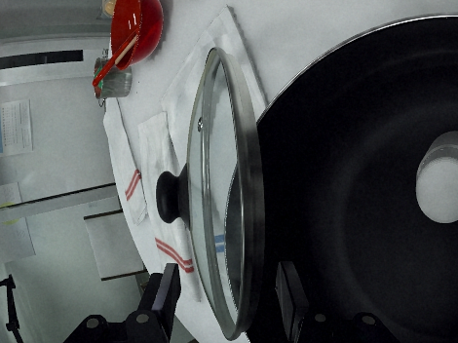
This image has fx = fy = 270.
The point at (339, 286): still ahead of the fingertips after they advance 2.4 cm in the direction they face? yes
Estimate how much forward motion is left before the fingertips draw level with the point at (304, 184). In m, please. That'd be 0.077 m.
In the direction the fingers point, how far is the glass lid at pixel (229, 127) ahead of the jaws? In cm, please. About 1.1 cm along the axis.
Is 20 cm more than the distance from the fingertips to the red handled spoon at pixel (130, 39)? no
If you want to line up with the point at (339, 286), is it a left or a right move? My answer: right.
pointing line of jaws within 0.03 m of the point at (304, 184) no
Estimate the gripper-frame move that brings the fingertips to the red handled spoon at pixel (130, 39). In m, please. Move the gripper 0.169 m to the left, 0.202 m up and 0.354 m forward.
